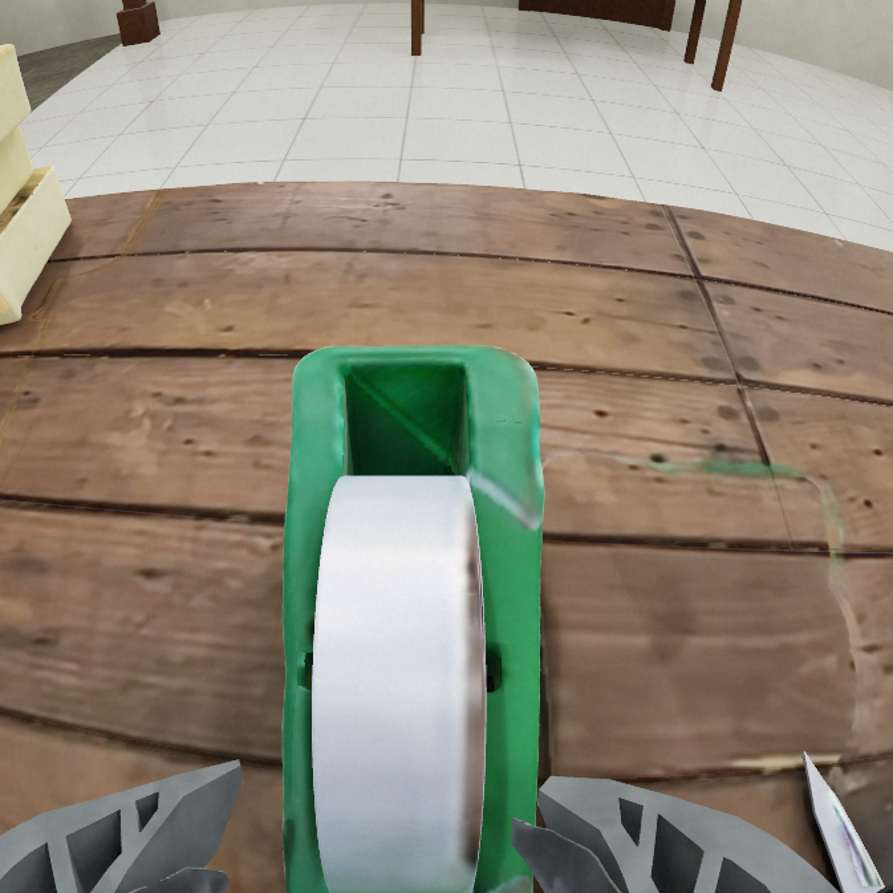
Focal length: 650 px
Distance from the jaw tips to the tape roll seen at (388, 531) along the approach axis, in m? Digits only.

0.019

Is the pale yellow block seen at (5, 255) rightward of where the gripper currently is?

no

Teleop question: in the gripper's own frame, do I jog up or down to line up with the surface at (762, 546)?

up

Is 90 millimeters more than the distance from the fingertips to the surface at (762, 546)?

no

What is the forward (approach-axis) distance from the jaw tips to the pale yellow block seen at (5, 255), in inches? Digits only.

9.7

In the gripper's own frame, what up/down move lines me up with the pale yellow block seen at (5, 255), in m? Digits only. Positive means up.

0.159

